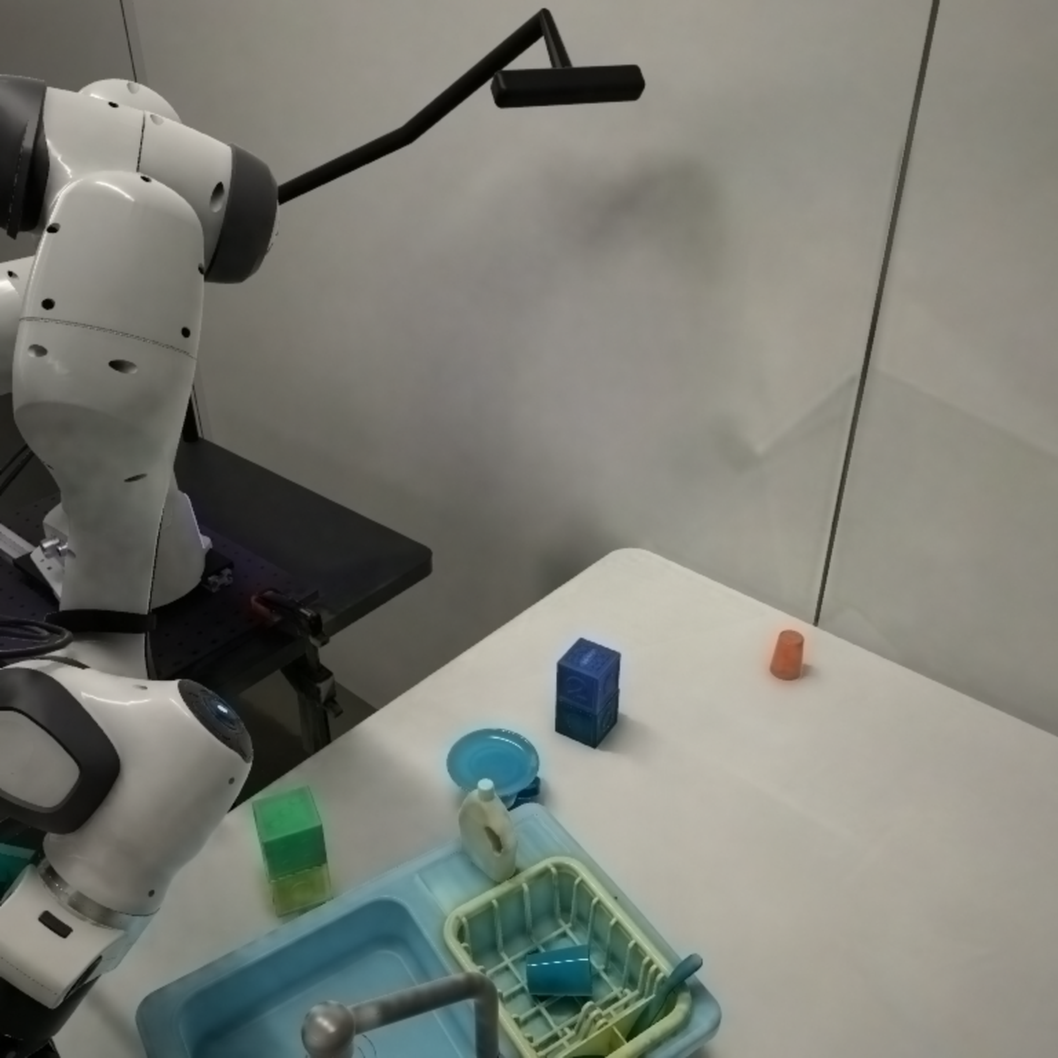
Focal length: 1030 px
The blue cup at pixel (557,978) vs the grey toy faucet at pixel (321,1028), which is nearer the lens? The grey toy faucet is nearer the lens.
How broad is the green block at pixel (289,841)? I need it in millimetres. 62mm, roughly.
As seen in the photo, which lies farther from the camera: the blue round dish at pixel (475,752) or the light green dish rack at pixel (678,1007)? the blue round dish
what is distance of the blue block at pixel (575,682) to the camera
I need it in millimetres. The blue block at pixel (575,682) sits about 1149mm away.
